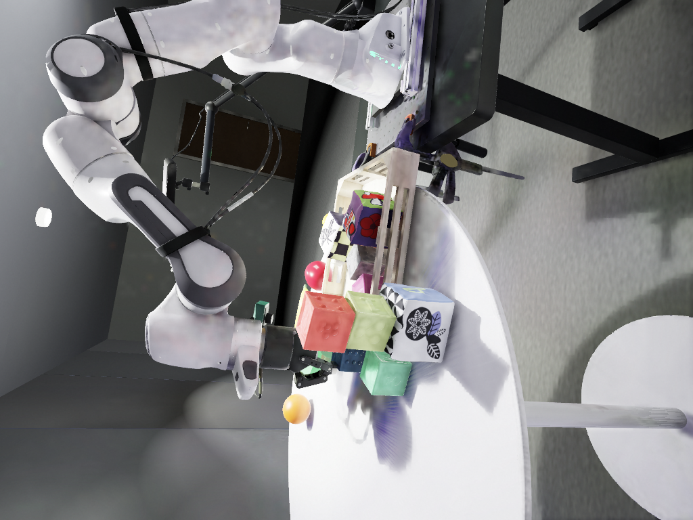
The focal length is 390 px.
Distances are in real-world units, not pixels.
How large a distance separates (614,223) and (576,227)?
0.154 meters

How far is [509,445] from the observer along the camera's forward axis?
0.389 meters

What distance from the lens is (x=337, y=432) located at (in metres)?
0.806

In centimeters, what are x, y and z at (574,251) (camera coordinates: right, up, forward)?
(91.5, 3.4, 155.4)

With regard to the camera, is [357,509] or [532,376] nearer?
[357,509]

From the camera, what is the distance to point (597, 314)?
1427 mm

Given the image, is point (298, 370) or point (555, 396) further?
point (555, 396)

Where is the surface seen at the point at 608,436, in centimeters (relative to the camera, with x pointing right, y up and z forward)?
(88.6, -59.7, 131.3)

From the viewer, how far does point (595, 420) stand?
3.239 ft

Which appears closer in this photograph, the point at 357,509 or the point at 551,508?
the point at 357,509

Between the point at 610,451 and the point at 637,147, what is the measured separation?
0.999 m

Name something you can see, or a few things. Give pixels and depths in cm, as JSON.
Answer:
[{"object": "orange sphere", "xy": [294, 409], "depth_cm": 95.2}, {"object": "wooden container", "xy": [396, 181], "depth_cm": 64.2}, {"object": "light green block", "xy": [377, 321], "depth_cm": 47.5}, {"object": "red block", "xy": [331, 326], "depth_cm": 46.0}, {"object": "patterned cube", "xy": [421, 307], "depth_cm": 47.4}]

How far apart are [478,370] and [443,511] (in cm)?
17.8

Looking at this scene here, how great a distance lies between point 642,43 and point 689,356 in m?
1.118

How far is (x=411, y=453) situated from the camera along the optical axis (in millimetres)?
544

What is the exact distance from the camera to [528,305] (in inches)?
68.14

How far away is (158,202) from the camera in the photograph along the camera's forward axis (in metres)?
0.592

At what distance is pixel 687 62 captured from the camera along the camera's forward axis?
1.271 m
